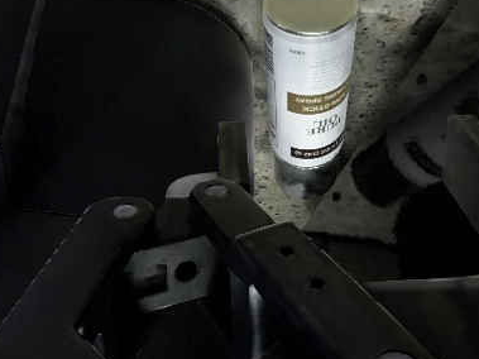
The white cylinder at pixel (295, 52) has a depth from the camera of 305 mm.
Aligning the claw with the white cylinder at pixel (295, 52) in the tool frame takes 2 mm right and 12 mm down.
